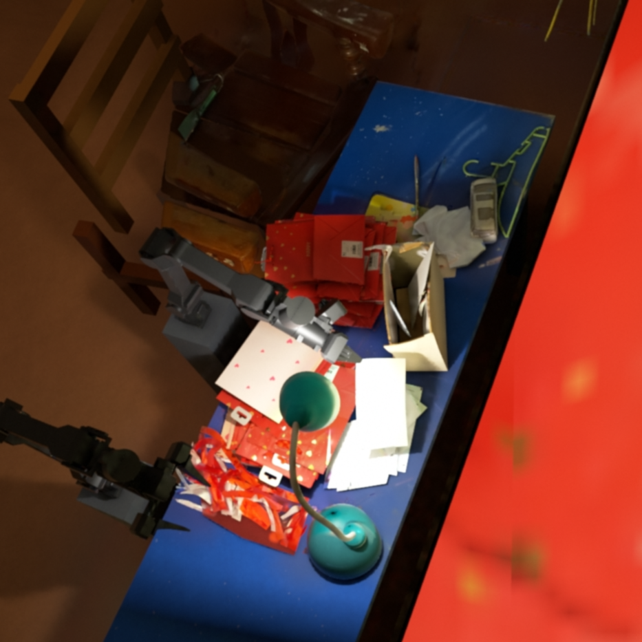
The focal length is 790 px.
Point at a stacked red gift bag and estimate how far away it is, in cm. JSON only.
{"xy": [376, 262], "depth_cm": 191.6}
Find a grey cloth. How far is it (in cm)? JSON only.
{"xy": [442, 228], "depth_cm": 195.5}
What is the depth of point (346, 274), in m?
1.880
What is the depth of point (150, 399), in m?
2.494
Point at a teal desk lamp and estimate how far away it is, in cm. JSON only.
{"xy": [303, 405], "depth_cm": 131.2}
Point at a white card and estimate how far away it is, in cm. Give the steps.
Position in the image: (383, 424)
Opposite edges: (380, 358), (382, 447)
Span in pixels = √((382 − 380)² + (447 − 358)²) = 89 px
Real span ≈ 19.3 cm
Distance = focal length × real span ÷ span in pixels = 790 × 19.3 ÷ 89 = 171.3 cm
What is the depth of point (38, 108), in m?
2.032
